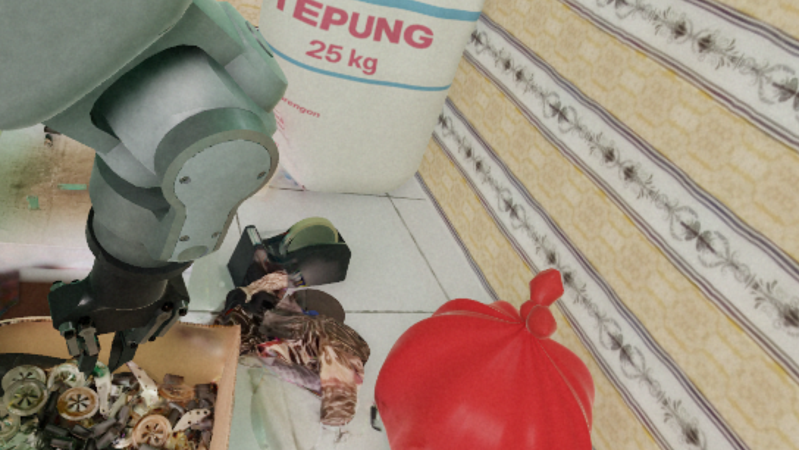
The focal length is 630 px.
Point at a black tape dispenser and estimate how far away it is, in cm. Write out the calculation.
Position in the image: (246, 265)
Opposite edges: (232, 255), (349, 258)
Size in pixels = sqrt((349 - 232)**2 + (258 - 255)**2) = 117 px
Actual size ~ 16.8 cm
Distance = focal length * actual size / size in pixels = 630 * 16.8 / 117 = 90.5 cm
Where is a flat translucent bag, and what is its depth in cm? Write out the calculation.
Position in the image: (297, 428)
Opposite edges: (249, 414), (318, 436)
Size in pixels = sqrt((318 - 249)**2 + (436 - 414)**2) = 72 px
Actual size ~ 8.0 cm
Distance = focal length * actual size / size in pixels = 630 * 8.0 / 72 = 70.0 cm
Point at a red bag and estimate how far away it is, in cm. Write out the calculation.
Position in the image: (445, 396)
Opposite edges: (389, 446), (593, 383)
Size in pixels = sqrt((593 - 389)**2 + (446 - 383)**2) = 214 px
Actual size ~ 23.3 cm
Distance = focal length * actual size / size in pixels = 630 * 23.3 / 214 = 68.6 cm
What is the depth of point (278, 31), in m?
1.00
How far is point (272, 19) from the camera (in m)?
1.01
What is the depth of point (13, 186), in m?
0.72
